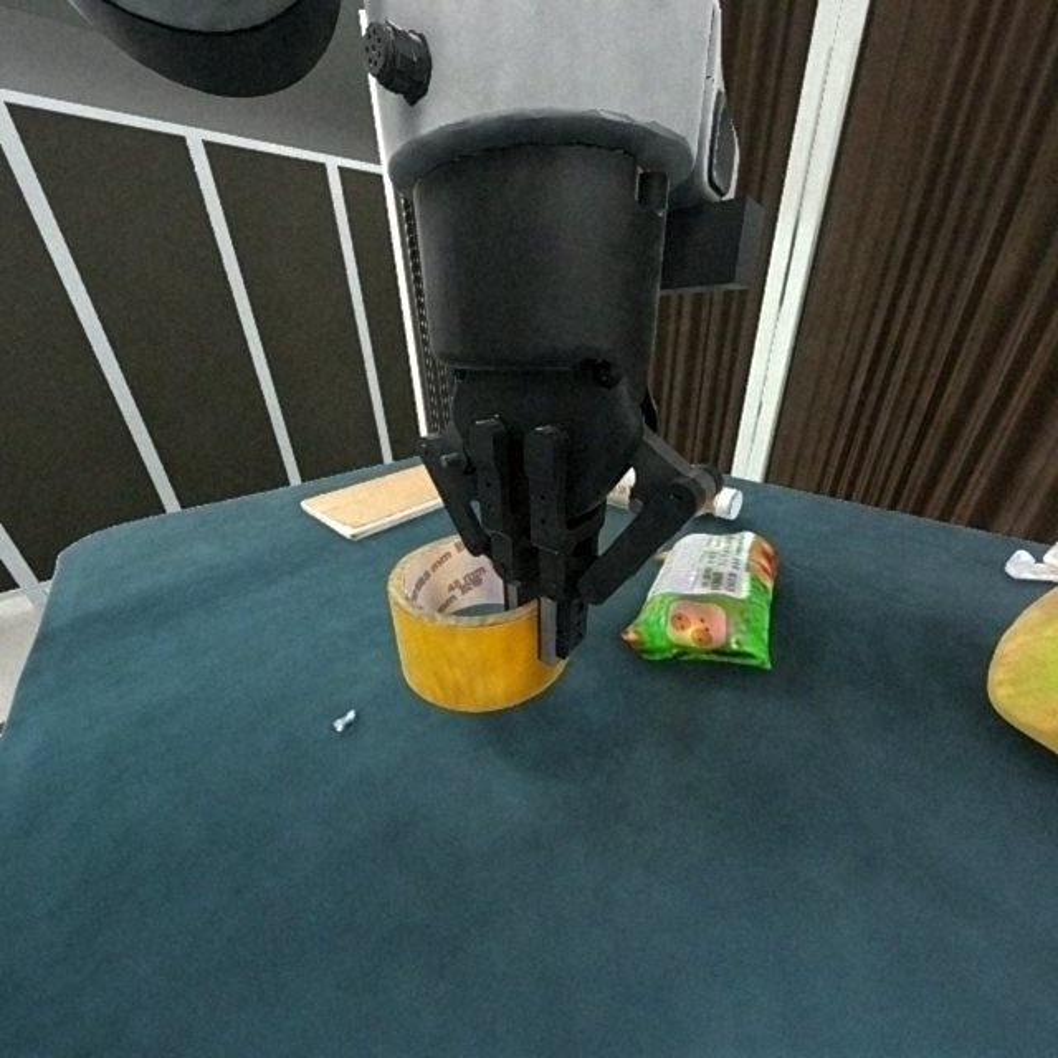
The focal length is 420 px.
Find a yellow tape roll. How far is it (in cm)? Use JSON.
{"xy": [468, 647], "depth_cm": 17.3}
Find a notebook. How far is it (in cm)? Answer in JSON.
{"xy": [364, 514], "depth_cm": 49.6}
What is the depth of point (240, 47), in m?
0.139
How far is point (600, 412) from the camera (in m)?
0.126
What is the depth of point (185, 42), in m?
0.135
